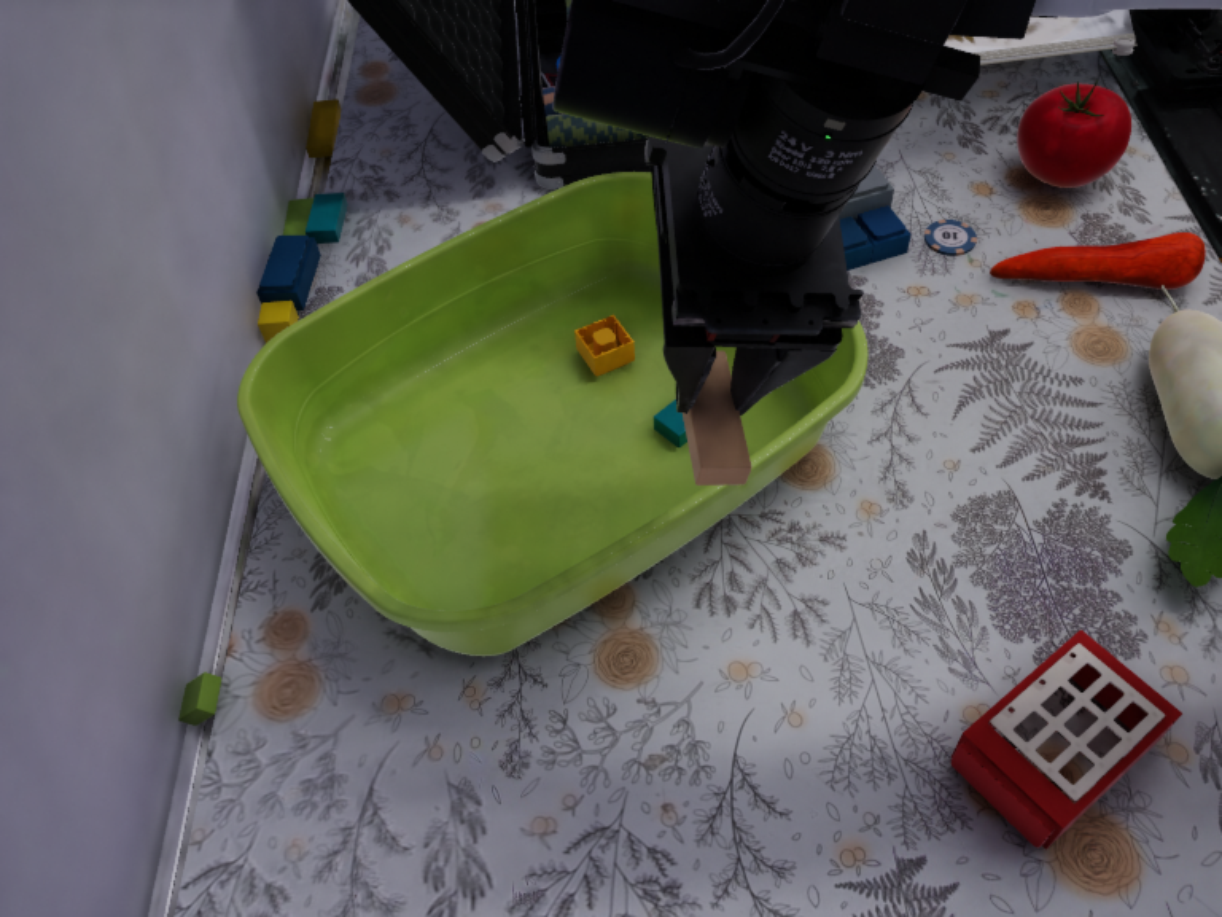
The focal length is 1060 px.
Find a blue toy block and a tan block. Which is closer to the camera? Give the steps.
Blue toy block: at (279, 273), depth ≈ 81.9 cm
Tan block: at (716, 429), depth ≈ 51.7 cm
Depths: 51.7 < 81.9
Closer: tan block
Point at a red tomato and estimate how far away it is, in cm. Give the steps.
Location: (1054, 134)
Edges: (1059, 87), (1090, 182)
Span in pixels = √((1090 − 1059)² + (182 − 87)²) = 100 px
Real span ≈ 7.8 cm
Distance = focal length × real span / span in pixels = 1060 × 7.8 / 100 = 82.7 cm
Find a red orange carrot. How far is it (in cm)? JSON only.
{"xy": [1176, 266], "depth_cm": 76.0}
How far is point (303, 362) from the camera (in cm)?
71.2
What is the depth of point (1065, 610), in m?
0.63
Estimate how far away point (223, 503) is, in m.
0.72
